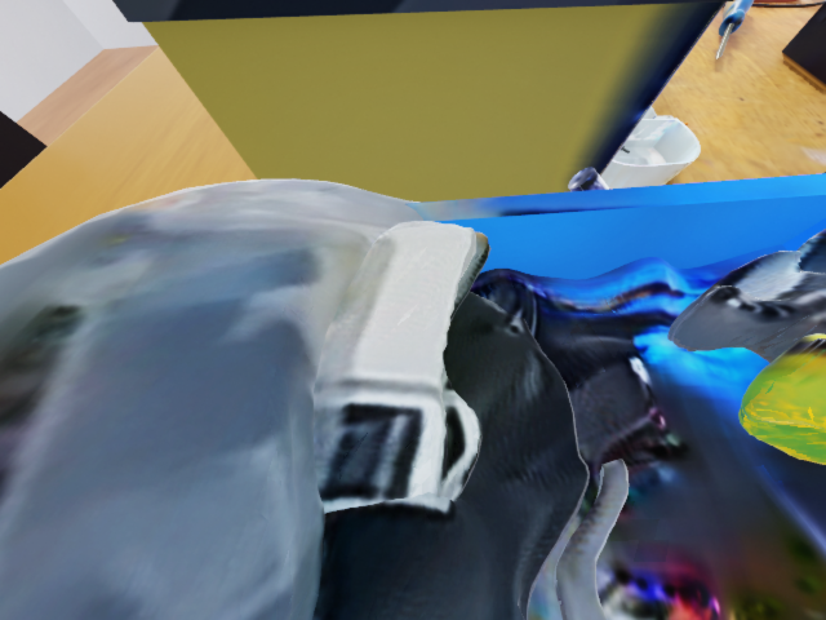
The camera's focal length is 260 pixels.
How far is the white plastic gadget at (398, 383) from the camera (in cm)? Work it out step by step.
Physical size ≈ 8.0 cm
Edge pixels: (393, 499), (407, 222)
Size in pixels = √((407 - 393)² + (499 - 222)²) = 277 px
Depth = focal length · physical size / size in pixels = 260 · 8.0 / 277 = 7.5 cm
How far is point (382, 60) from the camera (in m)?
0.126
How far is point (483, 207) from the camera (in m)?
0.104
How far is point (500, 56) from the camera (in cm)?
11.9
